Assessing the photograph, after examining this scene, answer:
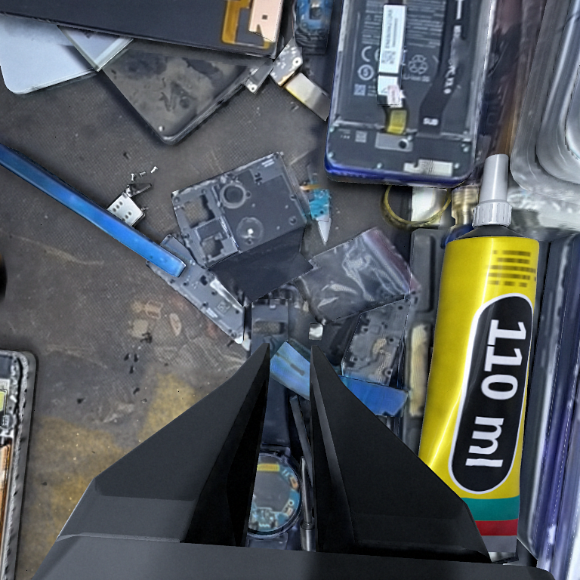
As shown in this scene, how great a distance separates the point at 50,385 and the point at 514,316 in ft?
0.766

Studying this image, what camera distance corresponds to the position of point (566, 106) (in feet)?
0.322

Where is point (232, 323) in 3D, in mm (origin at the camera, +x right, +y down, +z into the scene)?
(-31, 18, 154)

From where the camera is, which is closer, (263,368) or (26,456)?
(263,368)

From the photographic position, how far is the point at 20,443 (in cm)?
15.3

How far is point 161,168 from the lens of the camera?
16.3 cm

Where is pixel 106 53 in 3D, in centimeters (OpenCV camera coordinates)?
(-10.0, -12.9, 15.5)

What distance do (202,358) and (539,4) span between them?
0.234 metres

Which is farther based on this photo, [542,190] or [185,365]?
[185,365]

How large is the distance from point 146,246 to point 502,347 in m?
0.173

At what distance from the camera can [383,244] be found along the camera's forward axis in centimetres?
15.5

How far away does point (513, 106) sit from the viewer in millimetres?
130

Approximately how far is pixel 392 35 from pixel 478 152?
7.2 centimetres

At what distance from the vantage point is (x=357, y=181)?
0.143m

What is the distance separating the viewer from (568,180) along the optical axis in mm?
105

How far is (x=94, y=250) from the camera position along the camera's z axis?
0.531ft

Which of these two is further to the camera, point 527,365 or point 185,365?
point 185,365
